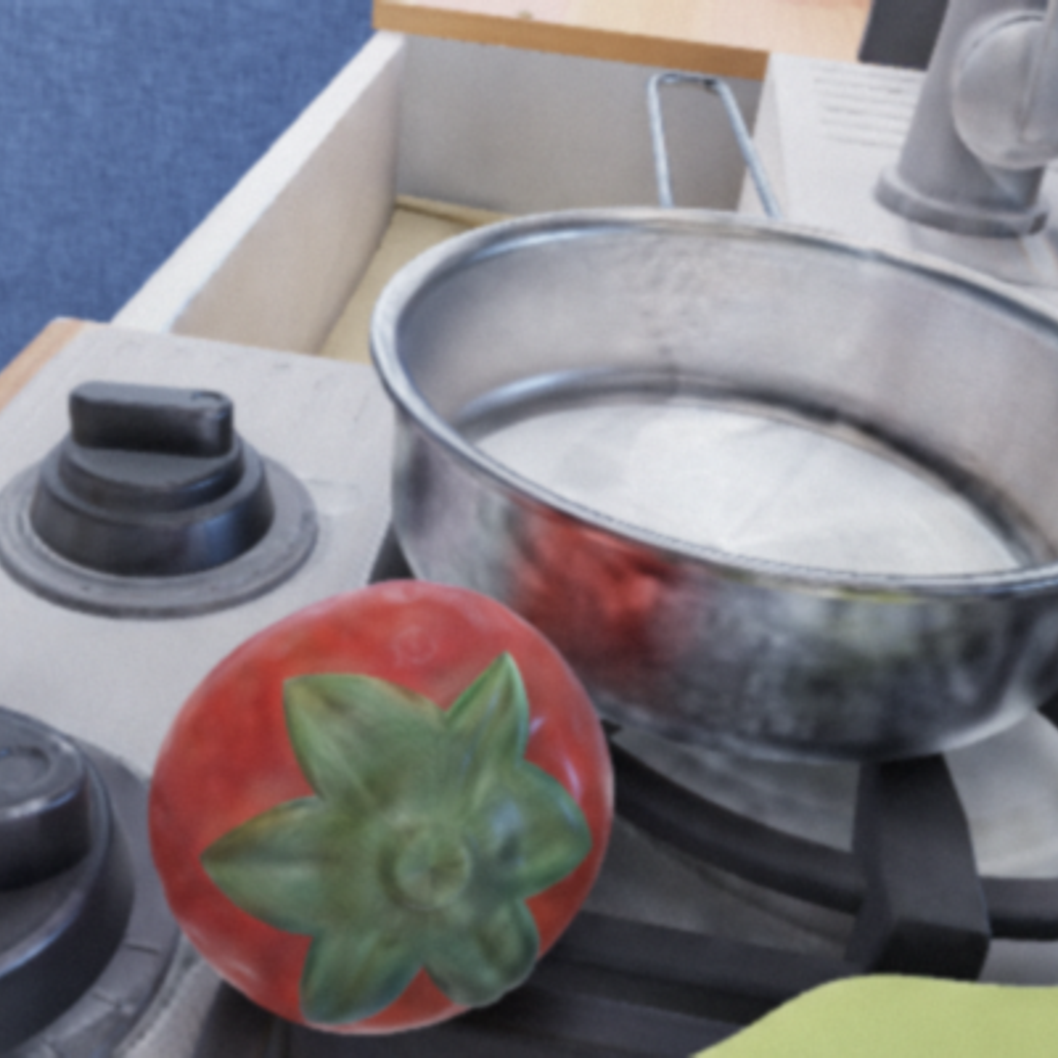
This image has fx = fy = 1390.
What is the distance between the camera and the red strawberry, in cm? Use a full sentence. By my estimate, the red strawberry is 11.2 centimeters from the camera.
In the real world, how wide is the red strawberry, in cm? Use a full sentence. The physical width of the red strawberry comes out to 4.0 centimeters.
